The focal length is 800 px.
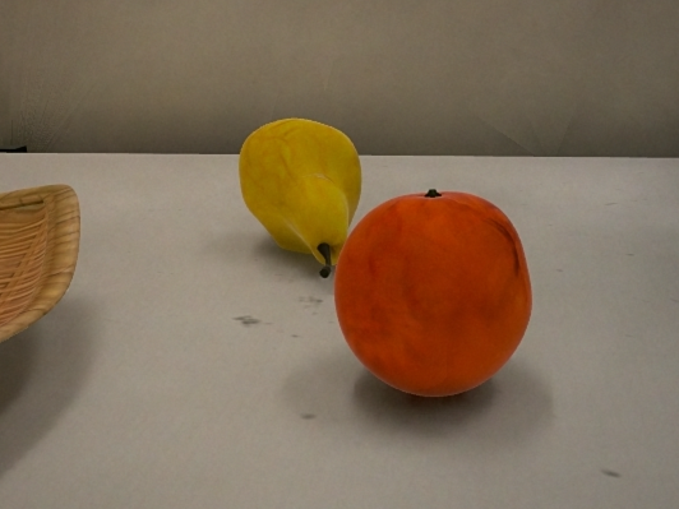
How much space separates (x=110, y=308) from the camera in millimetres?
362

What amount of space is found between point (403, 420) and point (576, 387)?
64 mm

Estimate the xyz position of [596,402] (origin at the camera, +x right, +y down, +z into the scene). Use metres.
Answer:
(0.085, 0.049, 0.267)

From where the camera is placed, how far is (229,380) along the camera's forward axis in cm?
28.9

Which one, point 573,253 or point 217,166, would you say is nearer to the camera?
point 573,253

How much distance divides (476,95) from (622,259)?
32.1cm

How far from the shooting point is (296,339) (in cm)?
32.2

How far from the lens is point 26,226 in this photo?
35.1 cm

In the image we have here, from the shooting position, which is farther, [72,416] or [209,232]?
[209,232]

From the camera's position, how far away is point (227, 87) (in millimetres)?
746

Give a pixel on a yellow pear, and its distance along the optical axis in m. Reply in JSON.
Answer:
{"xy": [310, 160], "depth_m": 0.405}

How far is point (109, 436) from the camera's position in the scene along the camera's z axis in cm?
25.4

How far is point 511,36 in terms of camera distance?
671 millimetres

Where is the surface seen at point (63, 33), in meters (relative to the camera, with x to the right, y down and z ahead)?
(-0.268, -0.214, 0.770)

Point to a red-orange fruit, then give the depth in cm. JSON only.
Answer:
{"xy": [435, 271], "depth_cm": 23.9}

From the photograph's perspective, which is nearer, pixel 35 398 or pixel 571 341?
pixel 35 398

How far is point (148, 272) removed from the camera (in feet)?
1.340

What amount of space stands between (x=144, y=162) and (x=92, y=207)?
0.153 metres

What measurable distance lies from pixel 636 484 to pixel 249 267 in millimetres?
235
